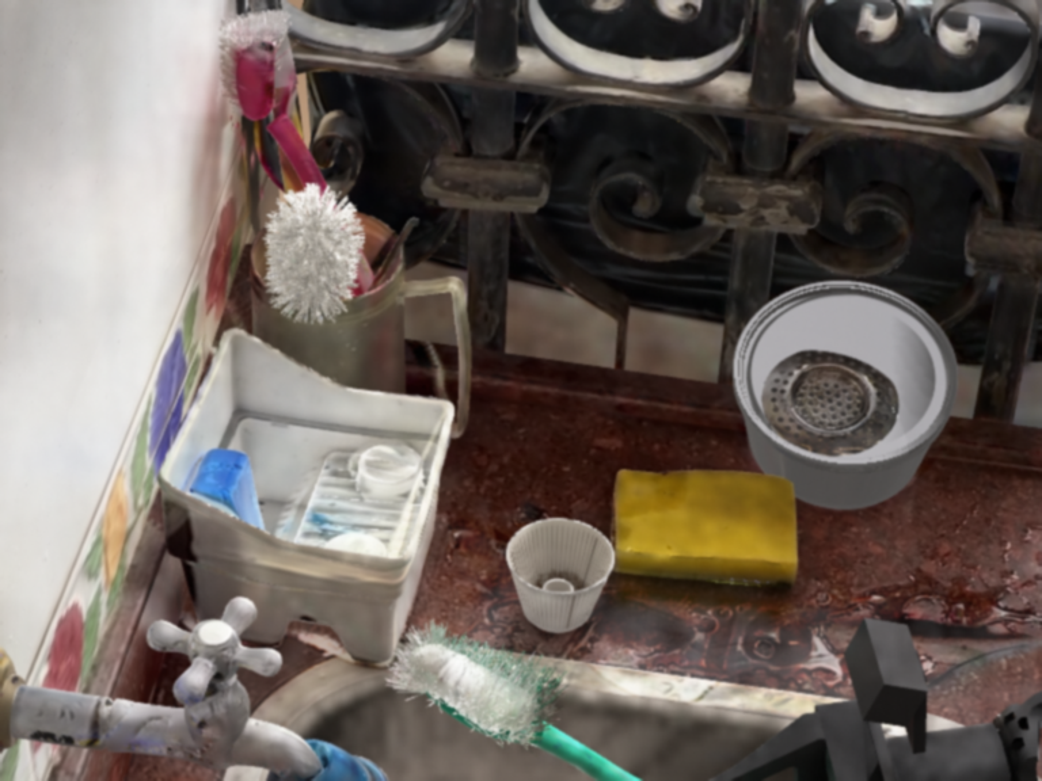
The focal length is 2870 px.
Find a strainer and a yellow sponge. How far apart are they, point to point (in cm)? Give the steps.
Strainer: at (801, 392), depth ≈ 169.5 cm
Yellow sponge: at (657, 511), depth ≈ 169.1 cm
Gap across the image ≈ 11.1 cm
Depth gap = 169.5 - 169.1 = 0.4 cm
Total distance = sqrt(gap across the image^2 + depth gap^2) = sqrt(11.1^2 + 0.4^2) = 11.1 cm
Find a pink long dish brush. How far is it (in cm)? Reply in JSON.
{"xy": [259, 31], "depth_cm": 161.1}
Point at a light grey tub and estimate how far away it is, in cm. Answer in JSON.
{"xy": [807, 479], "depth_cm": 169.7}
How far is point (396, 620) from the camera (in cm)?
160.5
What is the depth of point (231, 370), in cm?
164.9
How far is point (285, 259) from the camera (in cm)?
154.3
